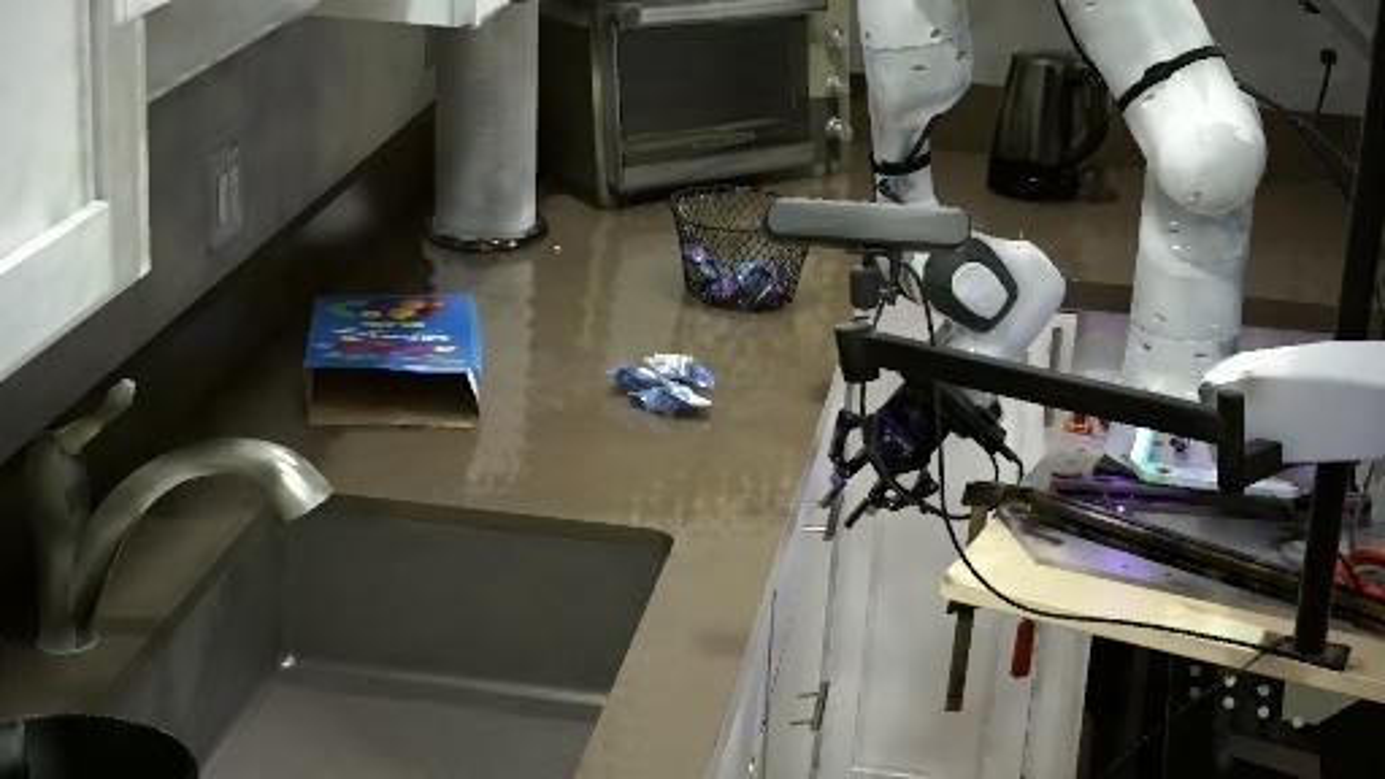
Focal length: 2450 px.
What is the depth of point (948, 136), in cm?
371.0
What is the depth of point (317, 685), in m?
2.34
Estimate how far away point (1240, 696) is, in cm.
322.1
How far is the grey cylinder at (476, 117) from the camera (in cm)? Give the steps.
Physical size ≈ 12.3 cm
Edges: (436, 117), (534, 117)
Size in the image = 534 - 436 = 98 px
Distance from the camera = focal length · physical size / size in the image = 2450 · 12.3 / 98 = 307.5 cm
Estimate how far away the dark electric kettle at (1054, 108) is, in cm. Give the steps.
Physical size ≈ 18.3 cm
Edges: (1042, 177), (1066, 48)
Size in the image = √((1066 - 1042)² + (177 - 48)²) = 131 px
Distance from the camera = focal length · physical size / size in the image = 2450 · 18.3 / 131 = 342.3 cm
